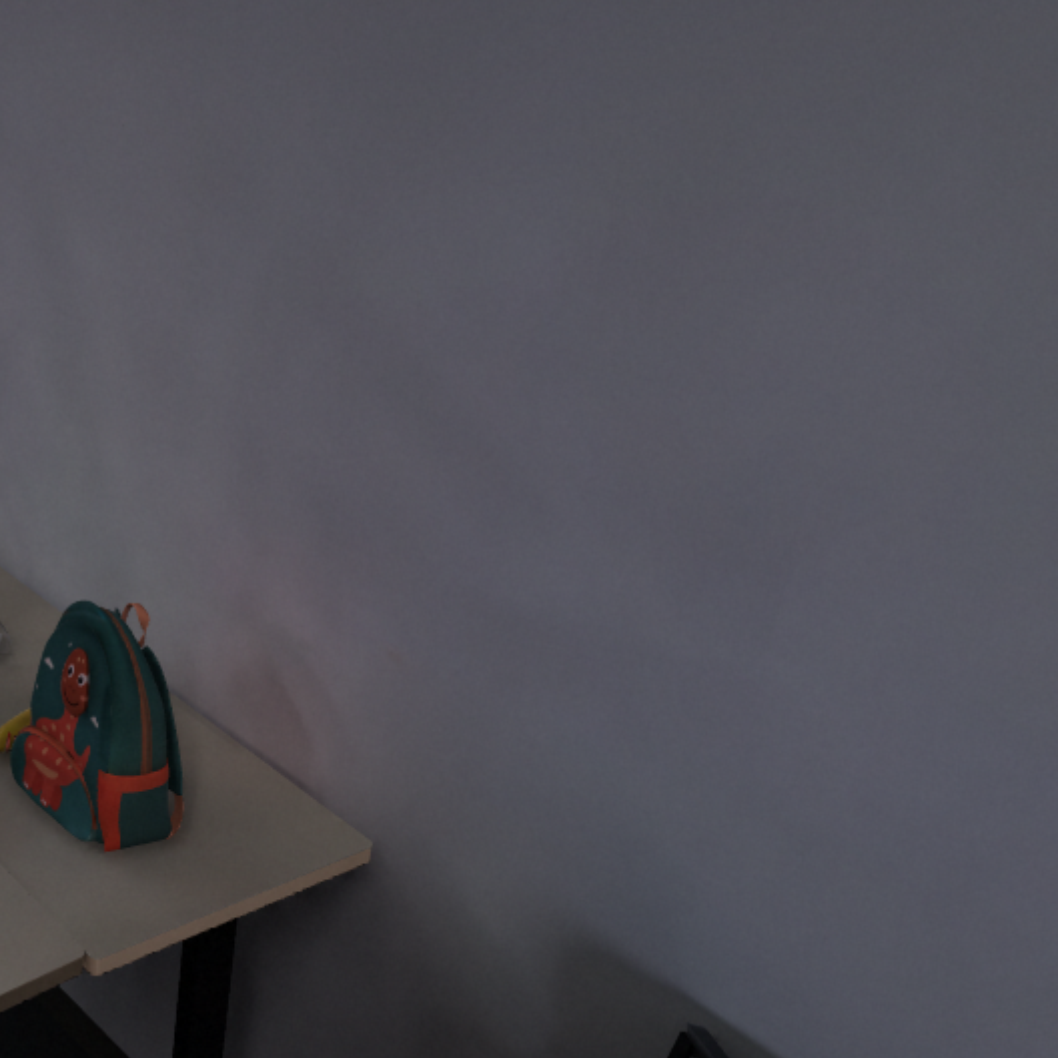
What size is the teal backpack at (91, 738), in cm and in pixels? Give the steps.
Actual span ~ 30.6 cm
Opposite edges: (69, 605), (110, 851)
Apparent span = sqrt((110 - 69)**2 + (851 - 605)**2) = 249 px
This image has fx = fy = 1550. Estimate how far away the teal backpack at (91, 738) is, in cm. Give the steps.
Depth = focal length * actual span / apparent span = 1550 * 30.6 / 249 = 190.5 cm
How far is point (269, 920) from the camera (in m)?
2.203
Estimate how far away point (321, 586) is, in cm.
197.3
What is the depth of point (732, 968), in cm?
159.1
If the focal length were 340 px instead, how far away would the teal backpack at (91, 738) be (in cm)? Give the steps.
Depth = focal length * actual span / apparent span = 340 * 30.6 / 249 = 41.8 cm
